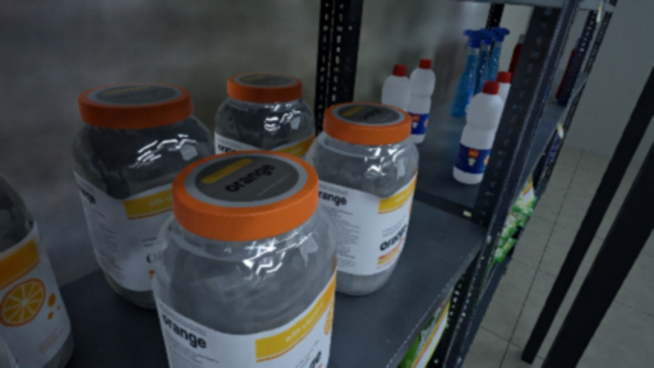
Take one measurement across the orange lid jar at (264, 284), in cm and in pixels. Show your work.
True size ≈ 14.6 cm
Edge pixels: (152, 284), (335, 284)
Size in the image = 335 − 152 = 183 px
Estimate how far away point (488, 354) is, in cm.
146.7
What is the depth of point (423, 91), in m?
0.930
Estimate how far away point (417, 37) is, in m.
1.829
